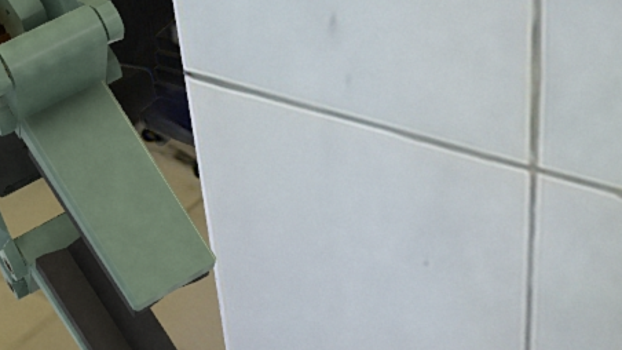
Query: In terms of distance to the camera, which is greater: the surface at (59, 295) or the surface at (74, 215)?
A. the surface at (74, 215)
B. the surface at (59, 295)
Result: B.
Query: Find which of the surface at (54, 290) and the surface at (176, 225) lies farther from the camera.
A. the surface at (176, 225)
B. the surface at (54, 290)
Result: B.
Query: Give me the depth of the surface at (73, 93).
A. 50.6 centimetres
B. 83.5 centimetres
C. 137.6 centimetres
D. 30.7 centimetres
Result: D.
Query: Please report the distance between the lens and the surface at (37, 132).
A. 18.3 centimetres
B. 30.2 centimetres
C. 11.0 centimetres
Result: B.
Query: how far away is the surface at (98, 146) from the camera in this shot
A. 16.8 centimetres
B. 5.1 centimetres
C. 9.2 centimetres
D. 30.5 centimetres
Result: D.
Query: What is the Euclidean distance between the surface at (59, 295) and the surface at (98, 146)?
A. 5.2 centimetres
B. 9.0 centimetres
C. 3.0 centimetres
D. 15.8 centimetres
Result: B.
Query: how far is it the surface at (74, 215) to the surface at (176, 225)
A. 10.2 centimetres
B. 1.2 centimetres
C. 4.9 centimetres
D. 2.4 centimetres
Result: D.
